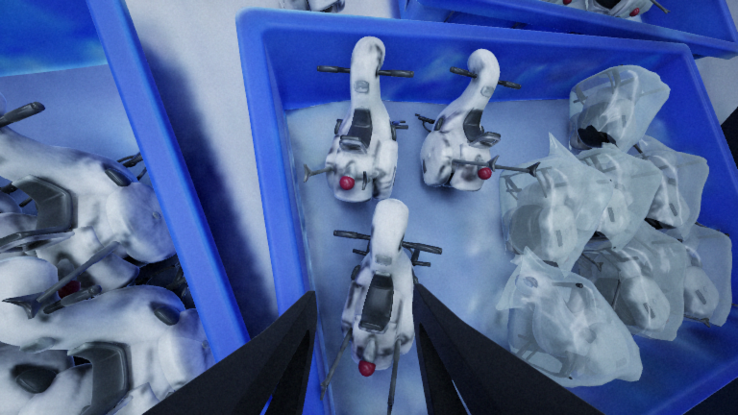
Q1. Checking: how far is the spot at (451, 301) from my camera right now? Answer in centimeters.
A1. 27.8

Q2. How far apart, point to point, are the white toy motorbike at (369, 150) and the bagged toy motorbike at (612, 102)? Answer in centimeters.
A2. 32.0

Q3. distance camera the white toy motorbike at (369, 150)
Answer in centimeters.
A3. 21.1

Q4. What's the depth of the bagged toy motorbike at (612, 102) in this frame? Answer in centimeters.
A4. 31.7

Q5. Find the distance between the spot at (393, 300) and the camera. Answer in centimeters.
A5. 19.8

